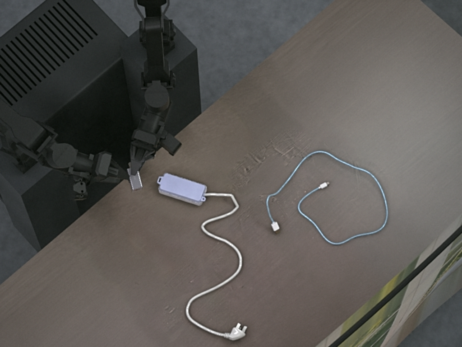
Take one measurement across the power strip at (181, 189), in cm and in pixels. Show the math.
Actual size ~ 5.3 cm
Edge pixels: (178, 199), (185, 179)
Apparent size = sqrt((185 - 178)**2 + (199 - 179)**2) = 21 px
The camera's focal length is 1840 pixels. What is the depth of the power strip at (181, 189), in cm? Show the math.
Depth = focal length * actual size / apparent size = 1840 * 5.3 / 21 = 464.4 cm
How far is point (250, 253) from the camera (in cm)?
449.2
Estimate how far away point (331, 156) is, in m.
4.554
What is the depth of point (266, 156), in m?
4.571
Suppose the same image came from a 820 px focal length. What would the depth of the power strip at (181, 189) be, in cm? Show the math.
Depth = focal length * actual size / apparent size = 820 * 5.3 / 21 = 207.0 cm
